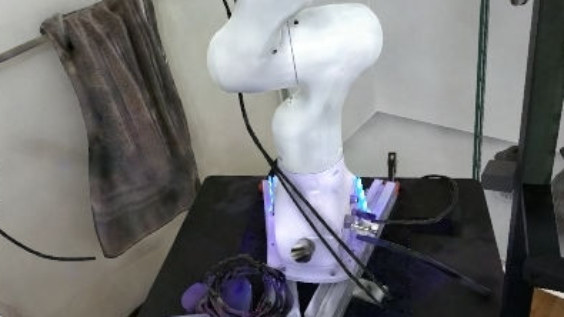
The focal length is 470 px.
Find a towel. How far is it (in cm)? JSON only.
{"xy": [96, 42], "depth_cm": 123.8}
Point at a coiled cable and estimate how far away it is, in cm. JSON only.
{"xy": [252, 267], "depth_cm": 75.0}
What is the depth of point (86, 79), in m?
1.24
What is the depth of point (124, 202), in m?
1.37
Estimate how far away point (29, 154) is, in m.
1.25
